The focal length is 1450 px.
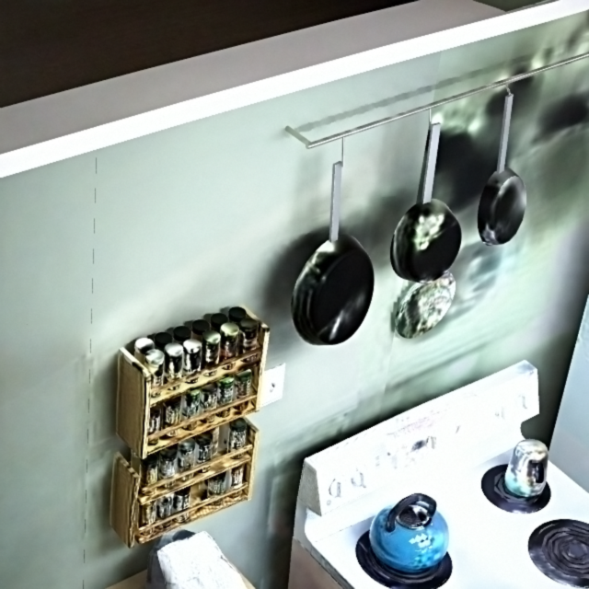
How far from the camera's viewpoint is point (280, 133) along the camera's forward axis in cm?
308.9

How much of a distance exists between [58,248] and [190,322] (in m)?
0.46

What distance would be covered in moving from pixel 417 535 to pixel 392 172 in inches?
35.69

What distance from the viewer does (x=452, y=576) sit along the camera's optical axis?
366.1 cm

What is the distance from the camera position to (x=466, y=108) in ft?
11.34

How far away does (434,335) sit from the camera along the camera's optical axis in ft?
12.77

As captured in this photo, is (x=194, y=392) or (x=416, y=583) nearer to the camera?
(x=194, y=392)

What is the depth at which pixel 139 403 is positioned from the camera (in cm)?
312.5

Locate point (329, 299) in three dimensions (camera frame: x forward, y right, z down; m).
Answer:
(3.242, 0.077, 0.011)

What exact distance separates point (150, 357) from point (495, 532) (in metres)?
1.20

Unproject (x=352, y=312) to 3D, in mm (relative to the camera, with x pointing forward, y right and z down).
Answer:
(3331, 134, 41)

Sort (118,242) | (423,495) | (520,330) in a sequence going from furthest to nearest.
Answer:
1. (520,330)
2. (423,495)
3. (118,242)

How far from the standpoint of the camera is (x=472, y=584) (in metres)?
3.64

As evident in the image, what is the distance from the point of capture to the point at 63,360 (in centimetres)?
302.7

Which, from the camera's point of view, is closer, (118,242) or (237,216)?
(118,242)

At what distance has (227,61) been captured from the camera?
3004 mm

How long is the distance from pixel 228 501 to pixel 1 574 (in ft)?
1.87
